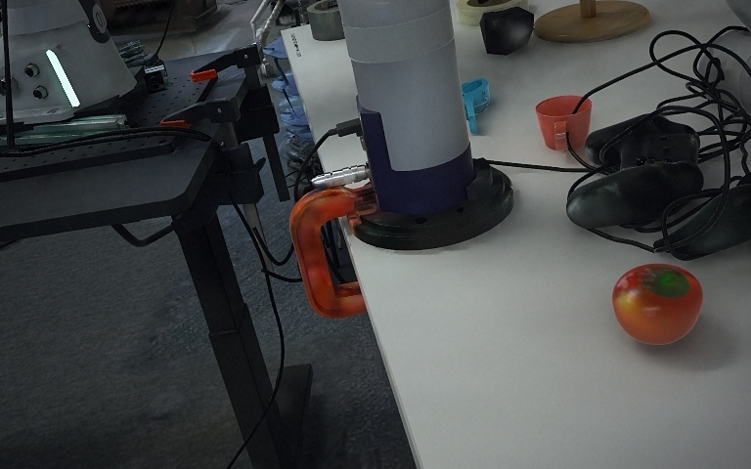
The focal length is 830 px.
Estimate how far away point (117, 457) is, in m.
1.68
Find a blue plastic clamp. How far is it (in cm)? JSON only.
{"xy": [478, 100], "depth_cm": 98.6}
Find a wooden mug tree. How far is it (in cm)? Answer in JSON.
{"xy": [582, 27], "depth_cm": 115.6}
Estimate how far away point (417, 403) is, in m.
0.56
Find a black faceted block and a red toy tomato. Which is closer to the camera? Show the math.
Black faceted block: pixel (504, 29), depth ≈ 113.2 cm
Red toy tomato: pixel (666, 315), depth ≈ 53.5 cm
Comparison: 53.5 < 113.2
Answer: red toy tomato
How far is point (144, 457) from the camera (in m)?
1.67
